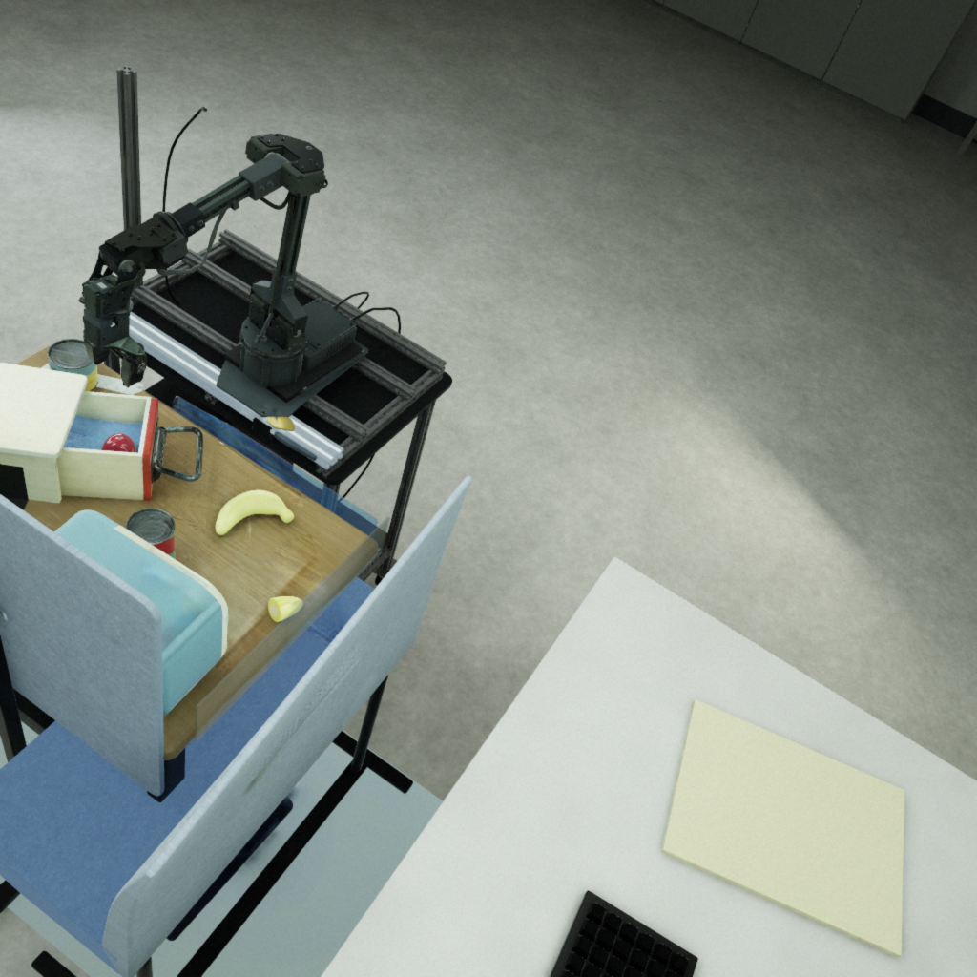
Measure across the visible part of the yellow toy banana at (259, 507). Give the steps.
Actual size ≈ 9.0 cm
Edge pixels: (217, 516), (284, 503)
Apparent size = √((284 - 217)² + (516 - 503)²) = 68 px
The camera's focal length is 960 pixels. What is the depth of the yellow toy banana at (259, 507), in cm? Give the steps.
Distance = focal length · actual size / apparent size = 960 · 9.0 / 68 = 127.1 cm
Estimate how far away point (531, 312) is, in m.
2.923
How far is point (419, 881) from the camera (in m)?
0.983
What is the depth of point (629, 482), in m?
2.521
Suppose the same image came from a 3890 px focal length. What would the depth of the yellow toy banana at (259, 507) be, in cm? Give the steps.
Distance = focal length · actual size / apparent size = 3890 · 9.0 / 68 = 514.9 cm
